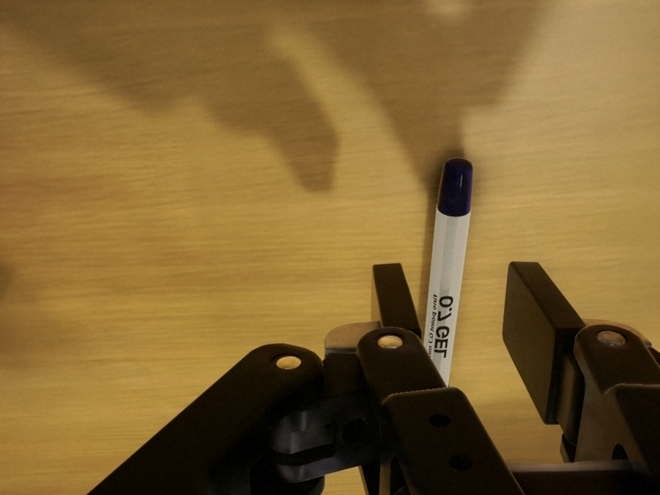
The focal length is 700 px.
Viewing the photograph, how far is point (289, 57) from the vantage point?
0.580 feet

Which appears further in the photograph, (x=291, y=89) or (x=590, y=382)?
(x=291, y=89)

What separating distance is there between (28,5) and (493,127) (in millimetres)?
121

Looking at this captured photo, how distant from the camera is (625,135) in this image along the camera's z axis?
7.51 inches

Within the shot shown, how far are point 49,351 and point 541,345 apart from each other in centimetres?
17.0

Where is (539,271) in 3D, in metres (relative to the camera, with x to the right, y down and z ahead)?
(0.048, 0.005, 0.161)

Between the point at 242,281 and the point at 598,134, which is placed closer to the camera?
the point at 598,134

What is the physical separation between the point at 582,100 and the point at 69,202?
0.146 m

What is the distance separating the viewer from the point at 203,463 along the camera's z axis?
0.094 meters

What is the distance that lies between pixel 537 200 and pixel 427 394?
11.7cm

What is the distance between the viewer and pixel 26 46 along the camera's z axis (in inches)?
6.87

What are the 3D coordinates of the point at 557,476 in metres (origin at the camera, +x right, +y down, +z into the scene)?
(0.031, 0.031, 0.096)

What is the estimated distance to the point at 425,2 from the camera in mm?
169

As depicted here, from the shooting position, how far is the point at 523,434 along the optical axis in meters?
0.269

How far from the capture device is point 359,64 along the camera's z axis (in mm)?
178

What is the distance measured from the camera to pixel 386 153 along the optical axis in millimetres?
194

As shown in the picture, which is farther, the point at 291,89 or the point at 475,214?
the point at 475,214

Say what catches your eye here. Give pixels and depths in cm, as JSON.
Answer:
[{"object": "white pen", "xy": [454, 223], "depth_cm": 19.6}]
